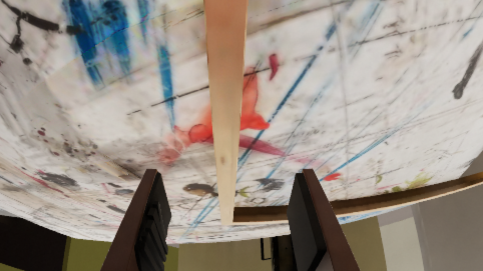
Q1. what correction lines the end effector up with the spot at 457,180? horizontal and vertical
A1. right by 329 mm, down by 129 mm

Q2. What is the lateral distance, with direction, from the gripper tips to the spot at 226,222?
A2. left by 2 mm

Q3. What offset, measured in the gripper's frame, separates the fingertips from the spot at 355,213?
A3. right by 139 mm, down by 135 mm, forward by 85 mm

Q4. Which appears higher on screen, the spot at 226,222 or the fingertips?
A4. the fingertips

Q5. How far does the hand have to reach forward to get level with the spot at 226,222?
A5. 81 mm

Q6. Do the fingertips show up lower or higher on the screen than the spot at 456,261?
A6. higher

